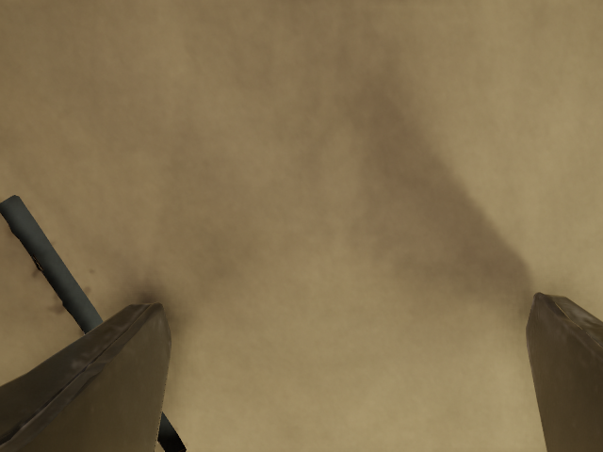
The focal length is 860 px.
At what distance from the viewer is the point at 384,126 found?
0.463ft

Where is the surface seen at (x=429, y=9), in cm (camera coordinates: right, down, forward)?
(2.0, -3.3, 13.3)

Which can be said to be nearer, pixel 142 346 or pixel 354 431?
pixel 142 346

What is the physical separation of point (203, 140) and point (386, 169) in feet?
0.101

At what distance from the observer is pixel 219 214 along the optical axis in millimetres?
147

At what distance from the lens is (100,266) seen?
151mm

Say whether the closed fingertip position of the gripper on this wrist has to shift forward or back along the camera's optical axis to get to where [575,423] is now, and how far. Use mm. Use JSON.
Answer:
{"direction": "back", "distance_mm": 21}

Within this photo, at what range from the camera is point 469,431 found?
0.545 feet

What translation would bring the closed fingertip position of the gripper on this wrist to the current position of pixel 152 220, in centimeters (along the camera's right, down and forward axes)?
(-3.2, -1.2, 0.5)

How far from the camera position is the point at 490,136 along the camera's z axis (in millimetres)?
142

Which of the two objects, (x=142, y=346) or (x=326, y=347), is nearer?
(x=142, y=346)

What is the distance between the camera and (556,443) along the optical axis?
0.438 ft

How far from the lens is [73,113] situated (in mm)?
140

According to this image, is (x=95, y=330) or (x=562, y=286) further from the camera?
(x=562, y=286)

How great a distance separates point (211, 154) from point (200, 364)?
0.041 m

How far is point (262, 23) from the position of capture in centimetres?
13.3

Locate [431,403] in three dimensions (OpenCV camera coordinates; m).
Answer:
(0.025, 0.034, 0.164)

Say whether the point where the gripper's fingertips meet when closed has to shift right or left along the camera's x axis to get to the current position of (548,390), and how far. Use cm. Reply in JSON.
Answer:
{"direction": "right", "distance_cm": 3.3}

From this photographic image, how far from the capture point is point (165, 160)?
0.470 ft

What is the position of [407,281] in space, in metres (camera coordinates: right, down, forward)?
(0.019, 0.010, 0.153)

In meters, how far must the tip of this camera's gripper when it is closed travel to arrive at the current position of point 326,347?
0.019

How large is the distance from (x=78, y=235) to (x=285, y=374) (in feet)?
0.148

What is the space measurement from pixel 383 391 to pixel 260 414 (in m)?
0.024

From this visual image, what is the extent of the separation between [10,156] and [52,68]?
1.7 centimetres

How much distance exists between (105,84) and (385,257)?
56 millimetres
